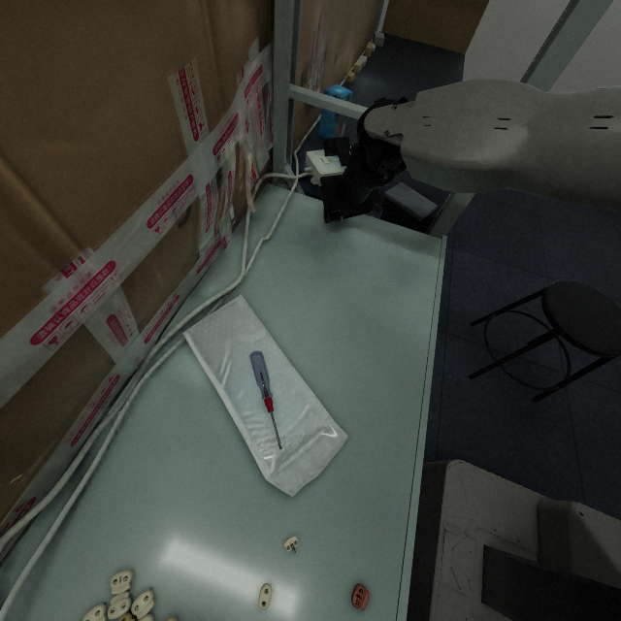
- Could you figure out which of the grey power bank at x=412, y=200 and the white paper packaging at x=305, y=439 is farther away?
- The grey power bank is further.
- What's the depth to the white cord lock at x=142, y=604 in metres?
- Close to 0.274 m.
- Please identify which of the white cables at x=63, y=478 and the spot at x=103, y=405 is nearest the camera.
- The white cables at x=63, y=478, it seems.
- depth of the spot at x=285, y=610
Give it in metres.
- About 0.288 m from the camera.
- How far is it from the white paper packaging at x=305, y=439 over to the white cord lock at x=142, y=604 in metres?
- My estimate is 0.218 m.
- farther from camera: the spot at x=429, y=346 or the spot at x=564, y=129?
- The more distant is the spot at x=429, y=346.
